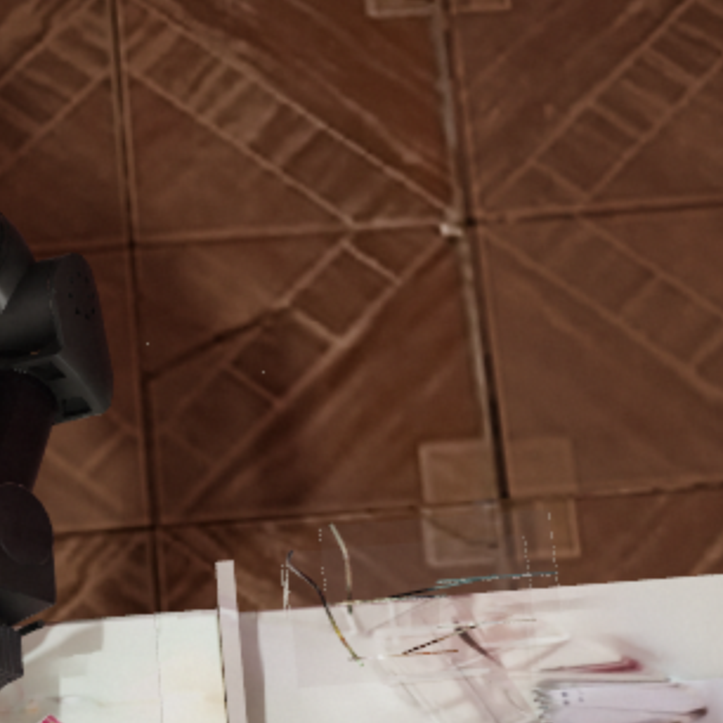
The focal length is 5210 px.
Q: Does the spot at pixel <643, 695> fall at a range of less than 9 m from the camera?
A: yes
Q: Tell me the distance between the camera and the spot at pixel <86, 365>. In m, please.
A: ~4.51 m
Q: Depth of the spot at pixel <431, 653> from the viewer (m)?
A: ~4.48 m
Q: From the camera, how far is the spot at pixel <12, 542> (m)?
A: ~4.35 m
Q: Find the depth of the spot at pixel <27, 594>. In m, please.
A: ~4.34 m
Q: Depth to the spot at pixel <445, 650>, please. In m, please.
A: ~4.48 m
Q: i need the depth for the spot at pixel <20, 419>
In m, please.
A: ~4.47 m
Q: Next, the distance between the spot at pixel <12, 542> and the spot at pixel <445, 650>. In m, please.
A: ~0.40 m
